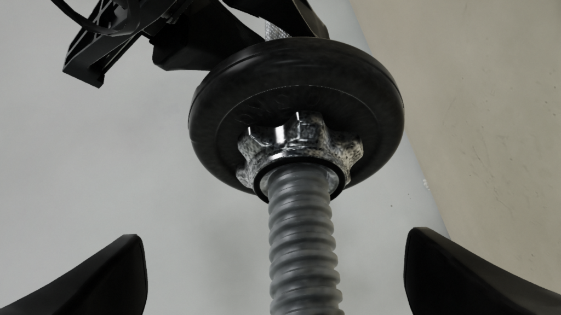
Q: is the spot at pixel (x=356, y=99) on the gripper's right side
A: Yes
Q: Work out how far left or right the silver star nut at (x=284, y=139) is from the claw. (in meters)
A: right: 0.004
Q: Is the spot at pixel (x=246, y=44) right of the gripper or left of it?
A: left
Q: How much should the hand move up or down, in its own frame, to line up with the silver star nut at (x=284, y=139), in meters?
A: up: 0.028
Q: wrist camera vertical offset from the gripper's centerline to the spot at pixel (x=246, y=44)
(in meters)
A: up: 0.060
